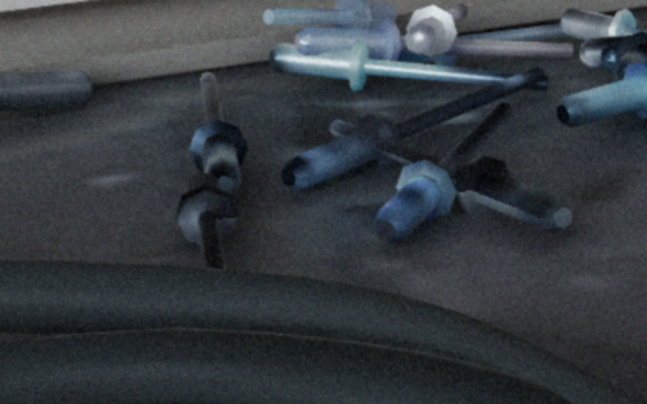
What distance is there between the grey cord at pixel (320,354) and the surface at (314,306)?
1.7 cm
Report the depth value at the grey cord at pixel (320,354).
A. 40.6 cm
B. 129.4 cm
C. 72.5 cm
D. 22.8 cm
D
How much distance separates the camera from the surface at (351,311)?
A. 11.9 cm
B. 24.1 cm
B
